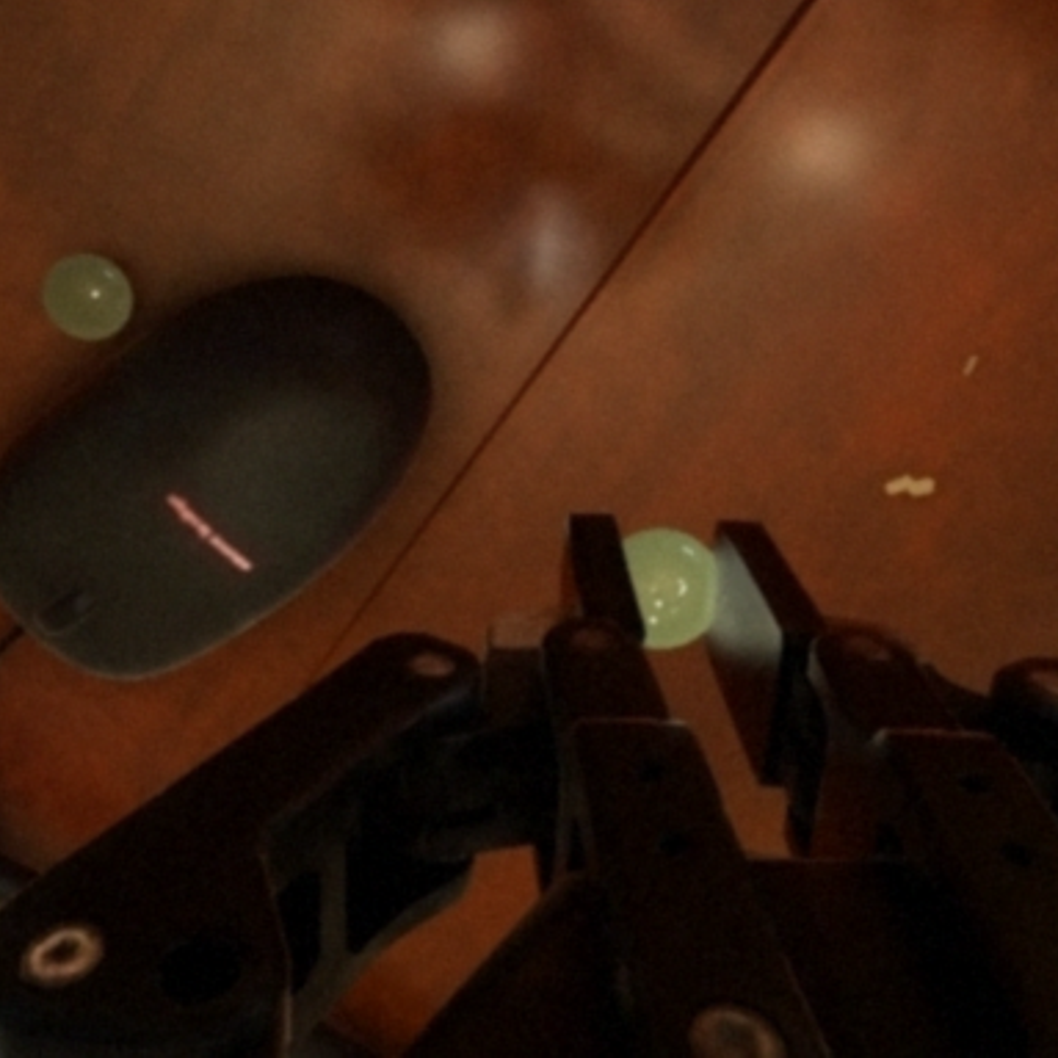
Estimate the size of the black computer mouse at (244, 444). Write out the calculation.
Physical size: about 10.3 cm
Edge pixels: (13, 618), (405, 324)
Size in the image = sqrt((405 - 13)^2 + (618 - 324)^2) = 490 px
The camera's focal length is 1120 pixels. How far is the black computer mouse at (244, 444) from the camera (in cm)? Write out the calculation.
Distance = focal length * physical size / size in the image = 1120 * 10.3 / 490 = 23.5 cm
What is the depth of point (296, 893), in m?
0.10
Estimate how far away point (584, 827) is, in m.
0.09
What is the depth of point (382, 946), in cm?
11.4
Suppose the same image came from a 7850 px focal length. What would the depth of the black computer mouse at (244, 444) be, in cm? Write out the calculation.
Distance = focal length * physical size / size in the image = 7850 * 10.3 / 490 = 165.0 cm
